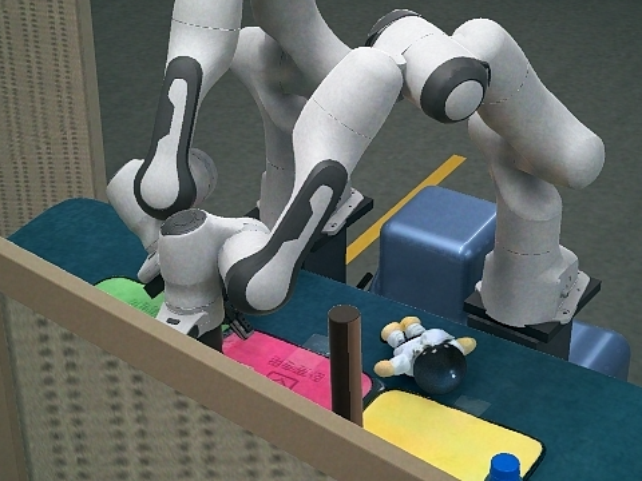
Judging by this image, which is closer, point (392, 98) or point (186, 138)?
point (392, 98)

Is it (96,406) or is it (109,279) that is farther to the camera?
(109,279)

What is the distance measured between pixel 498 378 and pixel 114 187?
71.3cm

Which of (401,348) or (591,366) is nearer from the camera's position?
(401,348)

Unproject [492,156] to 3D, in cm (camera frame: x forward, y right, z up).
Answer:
(247.1, 28.7, 14.0)

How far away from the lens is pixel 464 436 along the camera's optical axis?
7.687ft

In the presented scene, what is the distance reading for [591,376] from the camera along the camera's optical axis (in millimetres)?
2480

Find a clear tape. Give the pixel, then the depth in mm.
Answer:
[467,401], 2424 mm

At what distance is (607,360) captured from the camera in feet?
10.201

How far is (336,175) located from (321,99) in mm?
114

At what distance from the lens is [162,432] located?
100.3 centimetres

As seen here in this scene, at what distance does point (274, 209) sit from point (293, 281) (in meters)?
0.663

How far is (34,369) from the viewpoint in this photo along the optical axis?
3.550ft

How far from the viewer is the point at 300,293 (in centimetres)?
269.0

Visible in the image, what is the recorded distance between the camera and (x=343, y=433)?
34.08 inches

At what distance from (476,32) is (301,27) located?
1.489 ft

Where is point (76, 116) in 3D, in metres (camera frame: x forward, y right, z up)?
(3.365, -0.552, 0.280)

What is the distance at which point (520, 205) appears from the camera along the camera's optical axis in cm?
247.9
